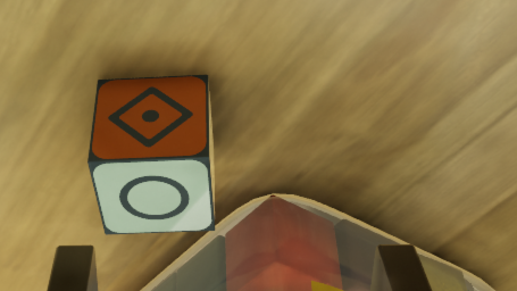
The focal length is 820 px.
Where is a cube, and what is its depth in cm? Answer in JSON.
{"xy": [135, 159], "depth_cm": 19.4}
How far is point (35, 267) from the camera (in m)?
0.28
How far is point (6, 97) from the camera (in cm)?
22.1
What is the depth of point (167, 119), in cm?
20.3
